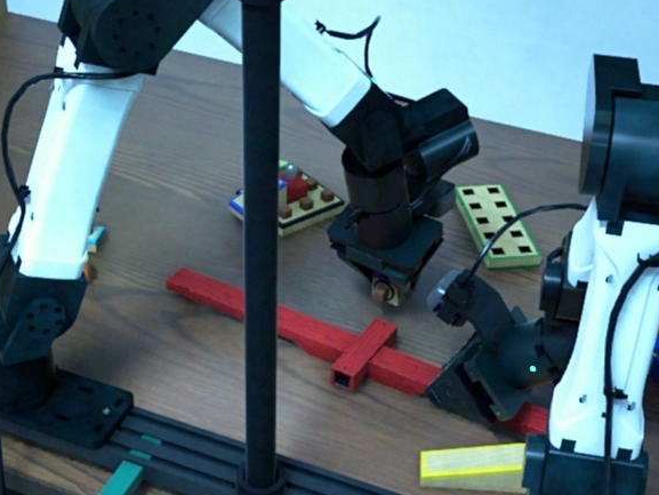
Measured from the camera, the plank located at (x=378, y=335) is 1157 mm away.
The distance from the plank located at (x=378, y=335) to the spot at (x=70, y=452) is 329 mm.
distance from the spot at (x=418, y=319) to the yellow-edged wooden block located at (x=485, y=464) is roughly 243 mm
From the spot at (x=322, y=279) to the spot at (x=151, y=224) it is 227 mm.
